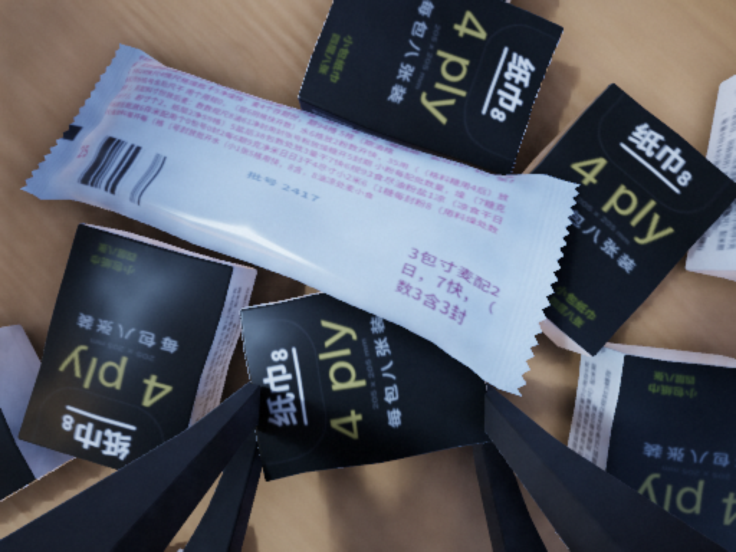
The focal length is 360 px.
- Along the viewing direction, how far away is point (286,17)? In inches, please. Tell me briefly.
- The z-distance from the camera to point (286,17) is 5 in.
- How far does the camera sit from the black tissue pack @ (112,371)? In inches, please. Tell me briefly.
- The depth at the black tissue pack @ (112,371) is 4 in.
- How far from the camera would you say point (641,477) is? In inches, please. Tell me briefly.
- The z-distance from the camera to point (641,477) is 4 in.
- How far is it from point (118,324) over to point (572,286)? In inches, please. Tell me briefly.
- The distance from point (118,324) to point (572,286) is 5 in.
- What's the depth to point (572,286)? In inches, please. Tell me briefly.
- Measured from the camera, point (572,286) is 4 in away.
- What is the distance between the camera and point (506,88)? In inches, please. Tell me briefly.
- Point (506,88) has a depth from the camera of 4 in.
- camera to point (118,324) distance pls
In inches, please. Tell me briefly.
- Point (118,324) appears at a camera distance of 4 in.
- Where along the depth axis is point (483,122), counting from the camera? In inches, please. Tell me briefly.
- The camera is separated from point (483,122) by 4 in.
